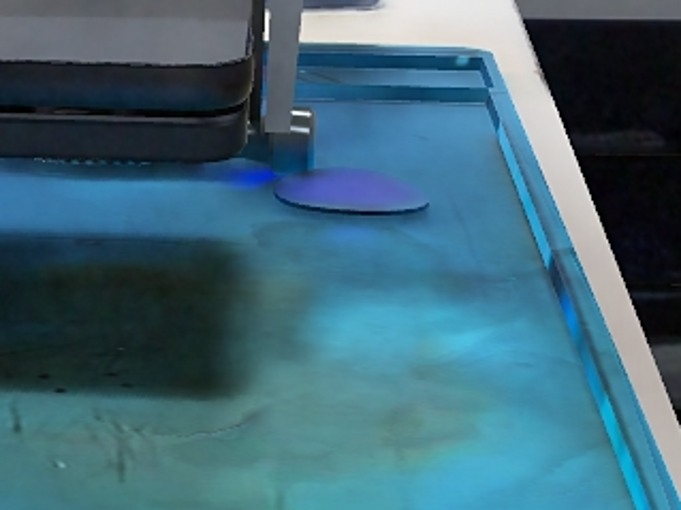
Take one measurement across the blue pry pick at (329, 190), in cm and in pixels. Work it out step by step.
True size ≈ 3.4 cm
Opposite edges: (273, 190), (422, 190)
Size in the image = 422 - 273 = 149 px
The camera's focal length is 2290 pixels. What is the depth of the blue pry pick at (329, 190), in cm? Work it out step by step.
Depth = focal length · true size / size in the image = 2290 · 3.4 / 149 = 52.3 cm
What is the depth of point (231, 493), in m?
0.363
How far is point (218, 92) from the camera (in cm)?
35.5
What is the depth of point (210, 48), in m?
0.394
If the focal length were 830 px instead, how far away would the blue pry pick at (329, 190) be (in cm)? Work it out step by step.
Depth = focal length · true size / size in the image = 830 · 3.4 / 149 = 18.9 cm
